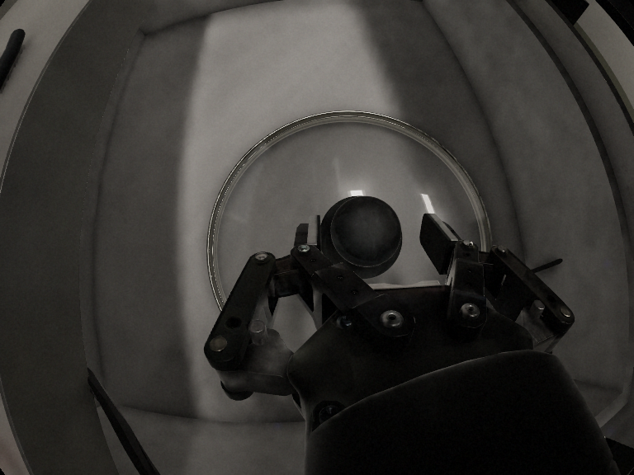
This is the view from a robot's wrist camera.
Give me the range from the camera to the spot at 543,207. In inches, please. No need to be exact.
7
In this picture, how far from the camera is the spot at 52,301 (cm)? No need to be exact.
5
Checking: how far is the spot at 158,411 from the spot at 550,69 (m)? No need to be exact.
0.47
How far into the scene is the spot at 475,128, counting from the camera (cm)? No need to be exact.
24
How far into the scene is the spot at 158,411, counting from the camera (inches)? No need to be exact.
8
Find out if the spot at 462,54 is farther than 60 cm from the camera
No.
